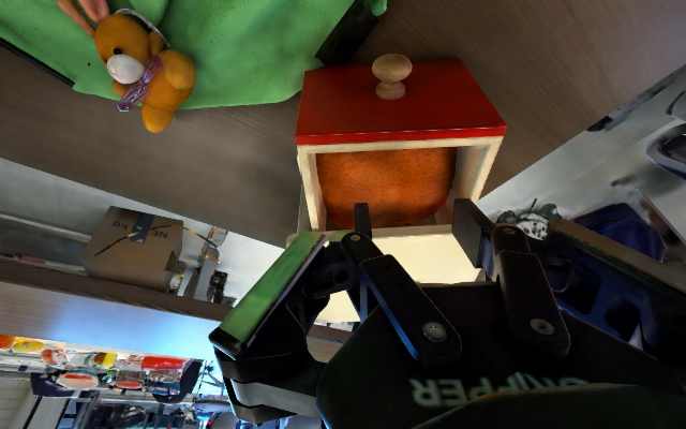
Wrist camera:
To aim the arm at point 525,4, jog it 0.08 m to the right and 0.11 m up.
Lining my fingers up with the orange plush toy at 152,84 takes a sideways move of 0.16 m to the left.
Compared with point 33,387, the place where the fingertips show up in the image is higher.
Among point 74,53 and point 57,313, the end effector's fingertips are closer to point 74,53.
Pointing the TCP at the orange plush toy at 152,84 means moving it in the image up.
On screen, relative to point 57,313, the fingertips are higher.
